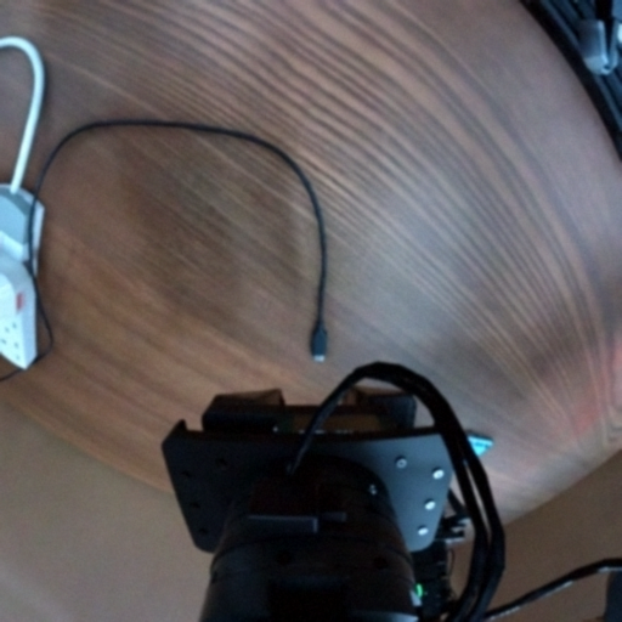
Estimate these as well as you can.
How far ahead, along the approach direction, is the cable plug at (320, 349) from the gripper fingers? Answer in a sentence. The cable plug at (320, 349) is 6.1 cm ahead.
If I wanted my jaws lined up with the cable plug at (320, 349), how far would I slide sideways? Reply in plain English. 0.6 cm to the right to line up with the cable plug at (320, 349).
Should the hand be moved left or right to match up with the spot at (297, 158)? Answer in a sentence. I'd say left.
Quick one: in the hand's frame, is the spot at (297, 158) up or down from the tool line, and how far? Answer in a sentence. The TCP, moving up or down in the tool frame to center on the spot at (297, 158), needs to go 14.8 cm up.
